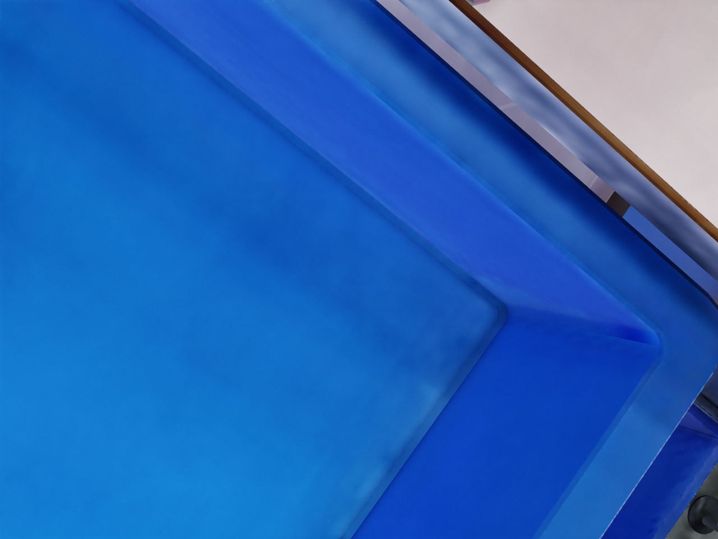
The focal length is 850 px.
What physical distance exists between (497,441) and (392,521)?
0.042 meters

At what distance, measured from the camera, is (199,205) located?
0.243 meters

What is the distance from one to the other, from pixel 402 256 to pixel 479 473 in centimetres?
6.9

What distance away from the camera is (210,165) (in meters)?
0.242

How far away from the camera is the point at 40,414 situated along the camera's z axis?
23.6 cm

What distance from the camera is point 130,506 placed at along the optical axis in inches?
9.62

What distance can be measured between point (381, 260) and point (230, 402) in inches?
2.43

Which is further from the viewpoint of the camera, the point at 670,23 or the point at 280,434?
the point at 280,434

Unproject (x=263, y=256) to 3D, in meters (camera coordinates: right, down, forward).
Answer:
(-0.028, -0.004, 0.248)

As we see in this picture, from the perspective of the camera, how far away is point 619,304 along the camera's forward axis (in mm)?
202

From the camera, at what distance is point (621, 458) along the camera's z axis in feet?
0.664

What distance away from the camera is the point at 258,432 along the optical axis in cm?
25.2

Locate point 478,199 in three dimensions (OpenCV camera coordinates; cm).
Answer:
(2.8, -1.6, 19.9)

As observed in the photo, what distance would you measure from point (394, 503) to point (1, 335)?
0.122 meters

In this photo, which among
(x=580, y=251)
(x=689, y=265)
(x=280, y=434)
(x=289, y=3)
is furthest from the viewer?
(x=689, y=265)

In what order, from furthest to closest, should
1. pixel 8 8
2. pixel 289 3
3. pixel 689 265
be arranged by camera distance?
pixel 689 265 → pixel 8 8 → pixel 289 3

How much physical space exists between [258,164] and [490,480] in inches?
4.31

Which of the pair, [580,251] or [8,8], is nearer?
[580,251]

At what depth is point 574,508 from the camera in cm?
20.0

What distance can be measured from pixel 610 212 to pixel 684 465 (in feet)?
2.847

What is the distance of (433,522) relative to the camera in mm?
232

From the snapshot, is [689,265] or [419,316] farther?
[689,265]

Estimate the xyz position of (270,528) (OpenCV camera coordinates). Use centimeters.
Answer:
(-2.7, 7.8, 25.5)
